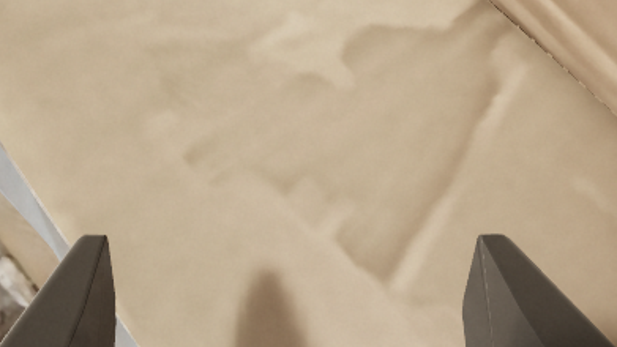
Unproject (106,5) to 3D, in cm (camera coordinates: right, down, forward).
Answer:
(-4.2, -3.5, 19.6)

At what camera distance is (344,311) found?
185mm

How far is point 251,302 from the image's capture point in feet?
0.598

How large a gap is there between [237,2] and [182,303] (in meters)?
0.067

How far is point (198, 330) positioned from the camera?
0.586 ft

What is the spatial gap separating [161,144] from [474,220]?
0.063 metres

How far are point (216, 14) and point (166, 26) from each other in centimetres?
1.1

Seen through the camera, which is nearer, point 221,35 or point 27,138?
point 27,138

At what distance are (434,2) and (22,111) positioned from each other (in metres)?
0.092

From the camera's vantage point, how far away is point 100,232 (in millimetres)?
179

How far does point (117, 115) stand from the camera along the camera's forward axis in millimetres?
187

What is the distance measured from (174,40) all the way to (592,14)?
83mm

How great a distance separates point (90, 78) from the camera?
0.188m

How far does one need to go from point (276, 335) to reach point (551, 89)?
78 millimetres

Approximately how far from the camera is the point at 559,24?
0.658ft

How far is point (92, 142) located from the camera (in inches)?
7.22

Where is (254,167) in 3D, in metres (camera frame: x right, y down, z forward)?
(-0.011, -0.001, 0.191)

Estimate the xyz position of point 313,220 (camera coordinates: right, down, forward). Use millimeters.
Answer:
(1, 9, 190)

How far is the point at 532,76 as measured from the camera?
20.5cm
